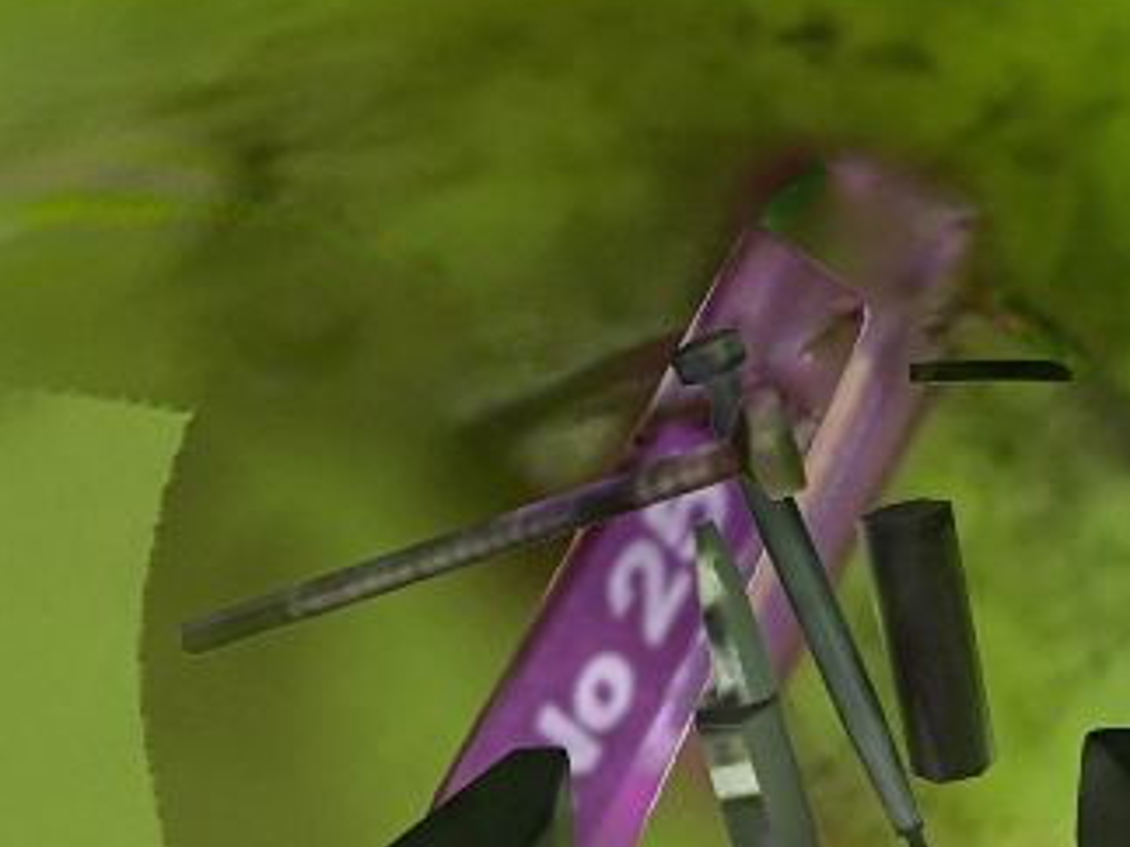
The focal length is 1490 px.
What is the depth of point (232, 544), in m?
0.144
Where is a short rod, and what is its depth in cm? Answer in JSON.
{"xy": [942, 698], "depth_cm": 14.9}
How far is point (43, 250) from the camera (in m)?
0.113
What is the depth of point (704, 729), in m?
0.145
